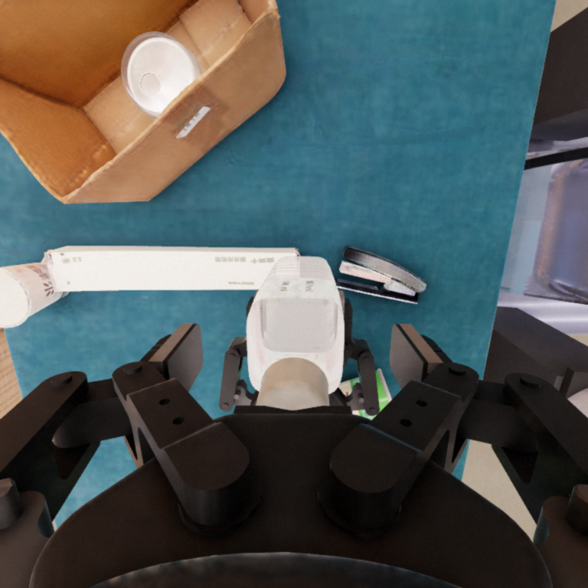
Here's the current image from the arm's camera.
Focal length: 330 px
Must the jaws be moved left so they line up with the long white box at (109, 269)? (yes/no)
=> Yes
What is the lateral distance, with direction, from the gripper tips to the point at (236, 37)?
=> Left: 6.7 centimetres
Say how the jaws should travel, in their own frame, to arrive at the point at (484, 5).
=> Right: 19.4 centimetres, up: 25.2 centimetres, forward: 28.1 centimetres
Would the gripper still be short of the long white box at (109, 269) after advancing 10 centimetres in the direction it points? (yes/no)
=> Yes
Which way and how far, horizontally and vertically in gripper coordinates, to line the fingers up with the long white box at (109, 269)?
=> Left: 23.2 centimetres, down: 2.5 centimetres
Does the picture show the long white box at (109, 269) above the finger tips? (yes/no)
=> Yes
